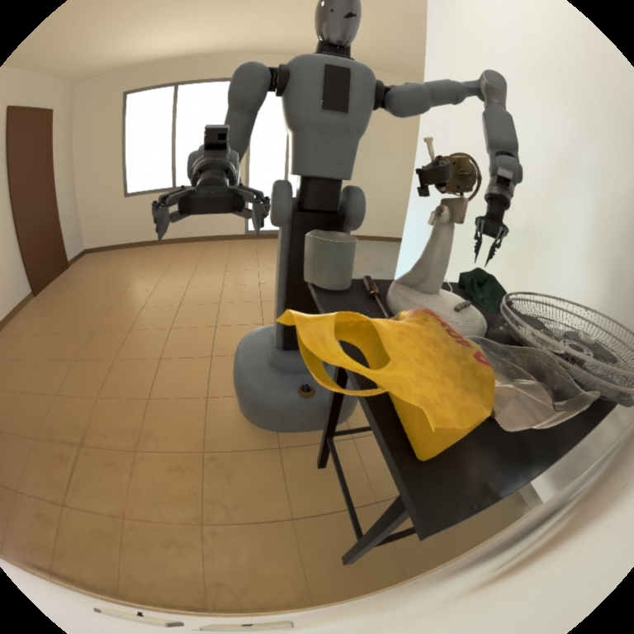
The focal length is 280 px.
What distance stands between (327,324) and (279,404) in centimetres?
79.6

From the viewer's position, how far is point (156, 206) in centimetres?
27.6

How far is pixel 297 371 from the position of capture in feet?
3.503

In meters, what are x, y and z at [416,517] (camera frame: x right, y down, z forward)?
(0.097, 0.195, 0.210)

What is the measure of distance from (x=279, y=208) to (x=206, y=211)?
425 millimetres

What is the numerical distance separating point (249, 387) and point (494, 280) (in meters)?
0.897

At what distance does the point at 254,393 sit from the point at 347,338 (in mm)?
814

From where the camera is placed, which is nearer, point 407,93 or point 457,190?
point 457,190

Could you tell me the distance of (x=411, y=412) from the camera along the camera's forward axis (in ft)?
0.834

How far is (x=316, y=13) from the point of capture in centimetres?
45.0

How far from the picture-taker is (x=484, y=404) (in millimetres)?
229

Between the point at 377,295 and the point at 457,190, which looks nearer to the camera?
the point at 457,190

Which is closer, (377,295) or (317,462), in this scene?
(377,295)

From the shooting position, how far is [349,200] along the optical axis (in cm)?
74.5

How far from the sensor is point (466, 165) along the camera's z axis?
427mm

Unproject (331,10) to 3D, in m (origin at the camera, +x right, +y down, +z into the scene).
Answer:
(0.039, -0.819, 0.414)

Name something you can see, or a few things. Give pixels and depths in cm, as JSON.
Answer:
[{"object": "green cloth", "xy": [492, 297], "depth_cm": 65.5}, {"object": "white fan stand", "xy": [461, 318], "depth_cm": 49.7}, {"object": "wire guard", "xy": [589, 376], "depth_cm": 26.5}, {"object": "clear plastic bag", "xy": [538, 400], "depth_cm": 22.6}, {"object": "yellow plastic bag", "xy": [443, 385], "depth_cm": 22.5}, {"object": "white wire fan grille", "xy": [566, 347], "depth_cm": 30.5}]

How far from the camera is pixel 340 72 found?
0.520 m
